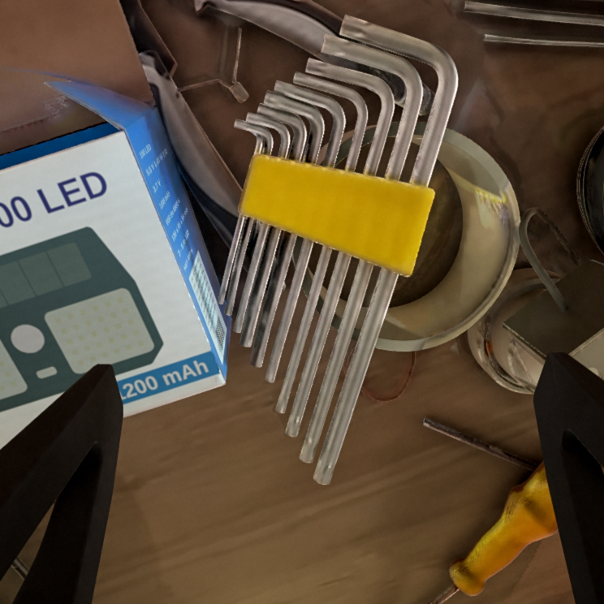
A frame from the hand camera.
nearer of the yellow screwdriver seen at (530,497) and pixel (165,314) - Pixel (165,314).
depth to pixel (126,579) - 0.330 m.
camera depth of the thin cord seen at (561,238) - 0.282 m.
